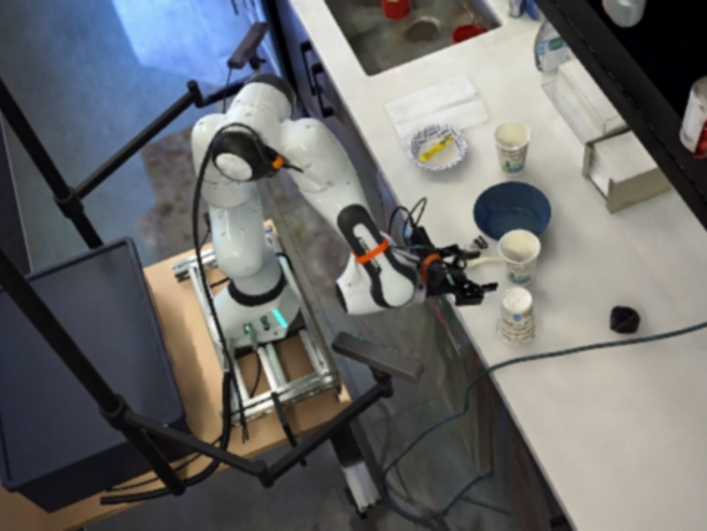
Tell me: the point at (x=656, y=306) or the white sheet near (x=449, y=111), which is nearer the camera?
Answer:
the point at (x=656, y=306)
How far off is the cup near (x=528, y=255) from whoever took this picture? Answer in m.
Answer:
2.08 metres
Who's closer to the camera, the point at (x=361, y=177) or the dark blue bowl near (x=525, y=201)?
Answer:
the dark blue bowl near (x=525, y=201)
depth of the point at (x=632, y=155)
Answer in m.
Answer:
2.13 metres
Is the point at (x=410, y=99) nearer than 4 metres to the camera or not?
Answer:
yes
